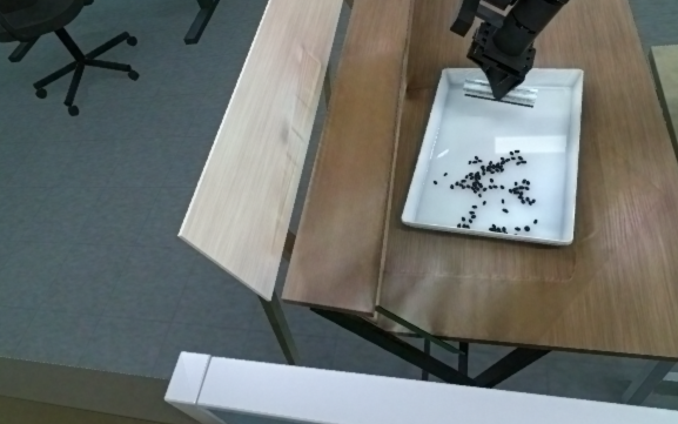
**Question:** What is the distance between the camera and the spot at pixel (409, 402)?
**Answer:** Roughly 16.9 inches.

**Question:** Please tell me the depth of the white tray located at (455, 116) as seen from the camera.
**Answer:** Roughly 38.5 inches.

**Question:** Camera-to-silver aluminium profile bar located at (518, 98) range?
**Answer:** Roughly 34.8 inches.

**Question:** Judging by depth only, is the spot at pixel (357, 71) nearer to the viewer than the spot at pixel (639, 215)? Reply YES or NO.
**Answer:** NO.

